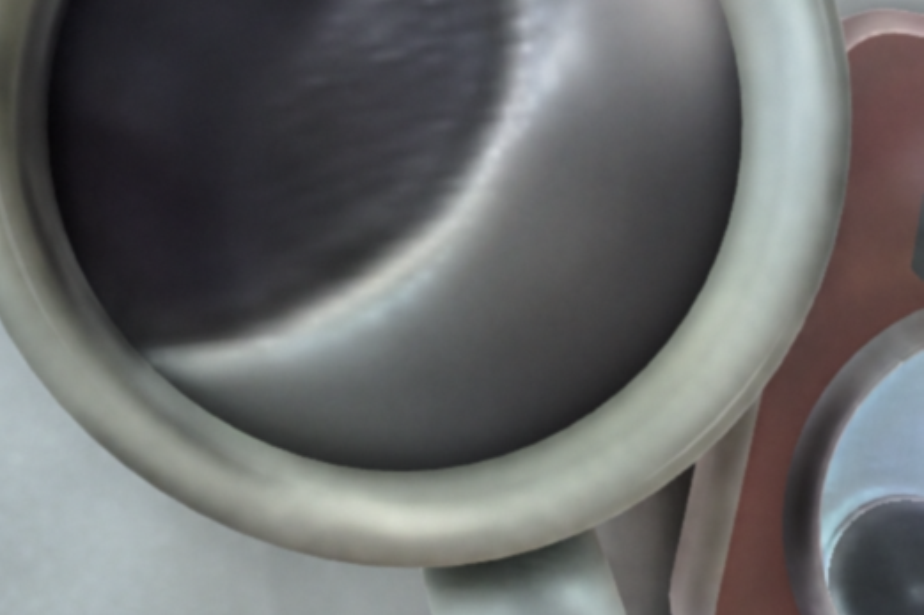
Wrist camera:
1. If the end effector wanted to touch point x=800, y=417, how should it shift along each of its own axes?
Travel 0.047 m to the right, 0.043 m down and 0.016 m forward.
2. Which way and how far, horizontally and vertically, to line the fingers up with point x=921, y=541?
0.060 m to the right and 0.055 m down, roughly.
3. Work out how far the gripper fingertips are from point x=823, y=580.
About 0.077 m.
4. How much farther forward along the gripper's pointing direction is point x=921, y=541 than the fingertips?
Approximately 0.010 m.
